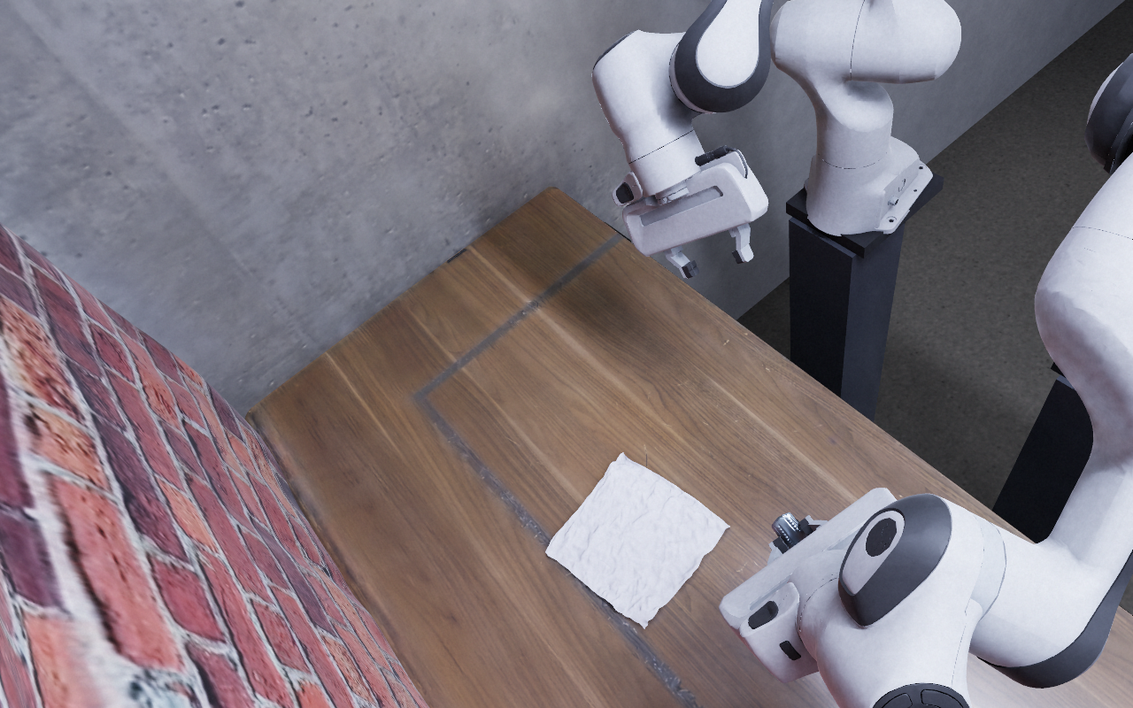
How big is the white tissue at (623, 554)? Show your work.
True span: about 19.6 cm
Endpoints: (594, 591), (677, 486)
Span in pixels = sqrt((677 - 594)^2 + (591 - 486)^2) = 134 px
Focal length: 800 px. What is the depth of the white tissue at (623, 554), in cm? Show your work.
Distance = focal length * true span / span in pixels = 800 * 19.6 / 134 = 117.0 cm
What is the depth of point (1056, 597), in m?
0.566
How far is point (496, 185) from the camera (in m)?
1.537
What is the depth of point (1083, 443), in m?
1.191
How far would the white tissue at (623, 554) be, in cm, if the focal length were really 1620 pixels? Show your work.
Distance = focal length * true span / span in pixels = 1620 * 19.6 / 134 = 237.0 cm
